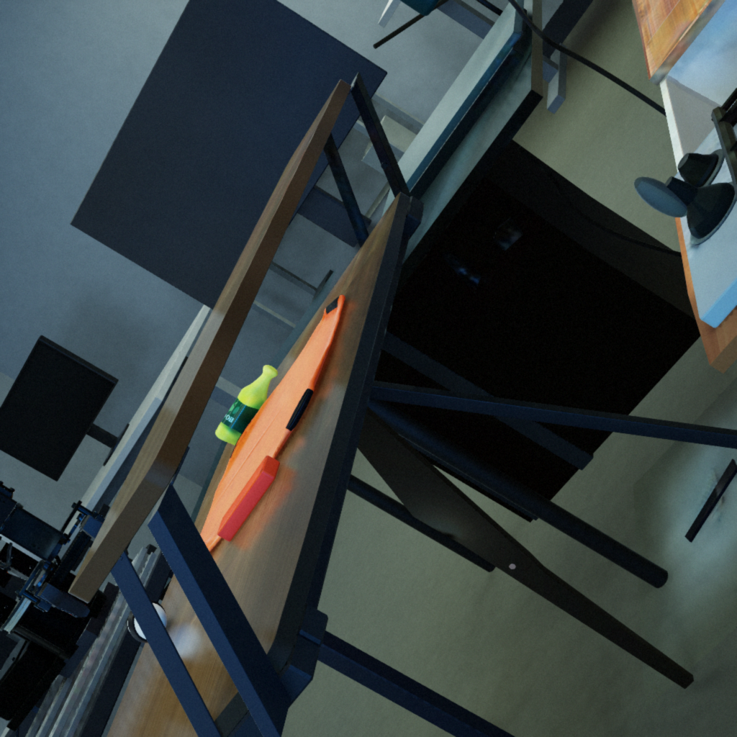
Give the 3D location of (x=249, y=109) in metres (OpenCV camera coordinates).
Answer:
(-0.199, -0.431, 2.161)

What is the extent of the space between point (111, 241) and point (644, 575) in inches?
42.95

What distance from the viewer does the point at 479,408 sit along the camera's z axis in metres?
1.579

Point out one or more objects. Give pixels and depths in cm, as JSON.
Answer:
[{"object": "red block", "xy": [240, 511], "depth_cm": 118.9}, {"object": "orange cloth", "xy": [260, 440], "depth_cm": 138.8}]

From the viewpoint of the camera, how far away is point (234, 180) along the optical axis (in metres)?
2.231

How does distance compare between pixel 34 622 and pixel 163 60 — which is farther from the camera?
pixel 163 60

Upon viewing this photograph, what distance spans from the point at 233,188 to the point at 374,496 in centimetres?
77.2

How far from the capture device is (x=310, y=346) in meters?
1.443

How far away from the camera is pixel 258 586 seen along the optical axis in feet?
3.174

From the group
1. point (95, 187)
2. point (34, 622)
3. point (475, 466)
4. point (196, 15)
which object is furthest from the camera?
point (95, 187)

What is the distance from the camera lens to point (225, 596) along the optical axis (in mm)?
781

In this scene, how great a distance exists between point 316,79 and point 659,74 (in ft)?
2.710

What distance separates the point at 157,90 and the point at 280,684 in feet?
5.024

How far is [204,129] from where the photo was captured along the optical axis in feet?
7.189

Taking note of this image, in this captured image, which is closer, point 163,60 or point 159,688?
point 159,688

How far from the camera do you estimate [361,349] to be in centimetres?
115.4

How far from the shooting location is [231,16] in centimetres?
208.4

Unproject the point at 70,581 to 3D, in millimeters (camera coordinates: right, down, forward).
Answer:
(-343, 245, 1493)
